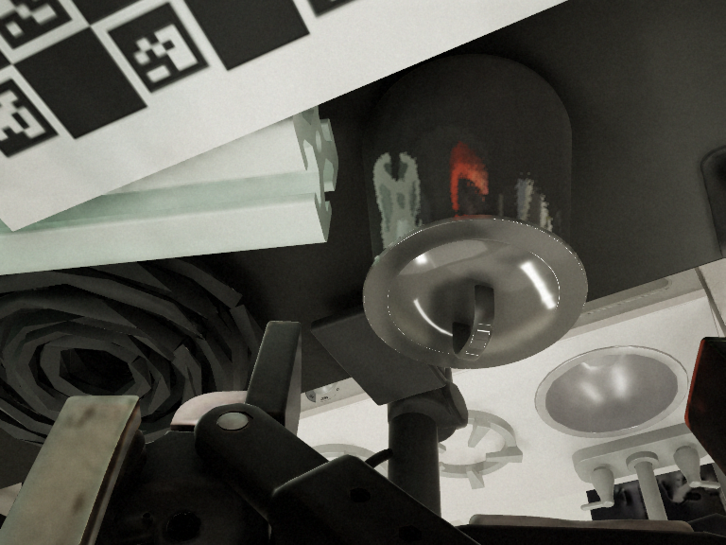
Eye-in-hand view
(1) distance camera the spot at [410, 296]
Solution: The depth is 0.175 m.
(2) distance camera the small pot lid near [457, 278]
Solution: The depth is 0.169 m.
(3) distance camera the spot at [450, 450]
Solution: The depth is 0.895 m.
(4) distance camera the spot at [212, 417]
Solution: The depth is 0.111 m.
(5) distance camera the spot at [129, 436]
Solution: The depth is 0.104 m.
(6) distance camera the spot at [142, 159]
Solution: The depth is 0.167 m.
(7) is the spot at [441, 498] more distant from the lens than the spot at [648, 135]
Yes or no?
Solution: Yes.
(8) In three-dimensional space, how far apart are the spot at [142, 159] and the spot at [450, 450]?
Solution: It's about 0.785 m.
